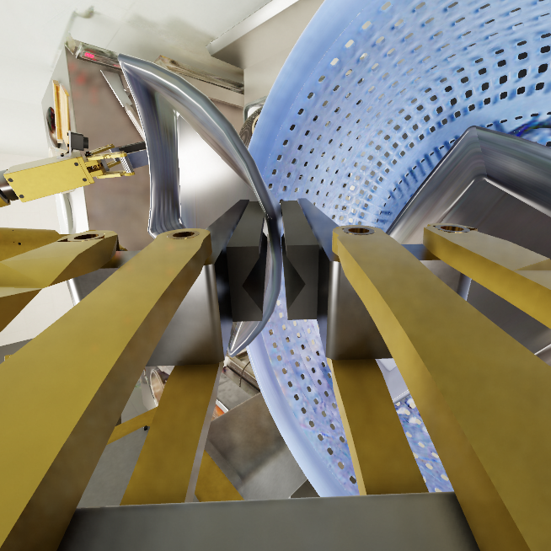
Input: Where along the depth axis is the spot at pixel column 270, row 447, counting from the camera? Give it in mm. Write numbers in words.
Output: five hundred seven millimetres
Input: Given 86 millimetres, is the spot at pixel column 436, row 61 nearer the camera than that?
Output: no
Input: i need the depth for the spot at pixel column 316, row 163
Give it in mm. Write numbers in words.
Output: two hundred fifty-seven millimetres
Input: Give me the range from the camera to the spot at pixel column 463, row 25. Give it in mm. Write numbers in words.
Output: one hundred sixty-five millimetres
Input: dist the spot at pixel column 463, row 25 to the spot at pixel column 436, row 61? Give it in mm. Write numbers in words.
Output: twenty-seven millimetres
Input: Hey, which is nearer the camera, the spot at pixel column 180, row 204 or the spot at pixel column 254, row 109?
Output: the spot at pixel column 180, row 204
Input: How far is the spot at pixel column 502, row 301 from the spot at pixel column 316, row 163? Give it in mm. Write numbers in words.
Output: one hundred eighty-three millimetres
